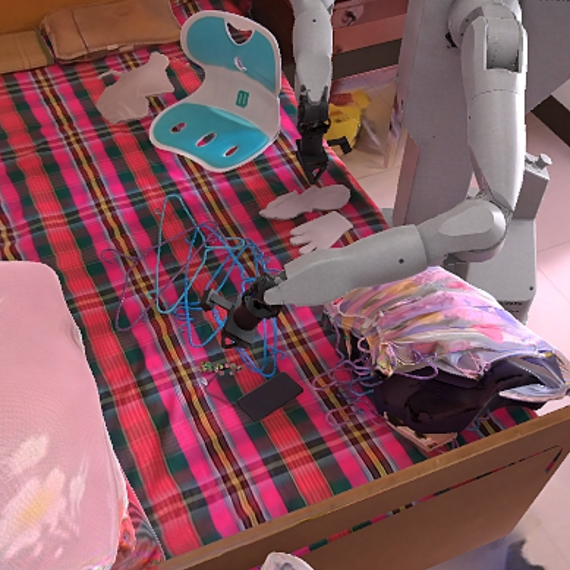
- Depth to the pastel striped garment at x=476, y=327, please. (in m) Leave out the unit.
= 1.91
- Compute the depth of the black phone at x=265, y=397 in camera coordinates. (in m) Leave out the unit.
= 1.92
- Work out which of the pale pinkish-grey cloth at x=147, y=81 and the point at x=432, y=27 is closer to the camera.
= point at x=432, y=27
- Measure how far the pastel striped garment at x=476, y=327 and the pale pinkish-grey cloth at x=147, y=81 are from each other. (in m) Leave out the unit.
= 1.39
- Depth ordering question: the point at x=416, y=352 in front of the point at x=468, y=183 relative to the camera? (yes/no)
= Yes
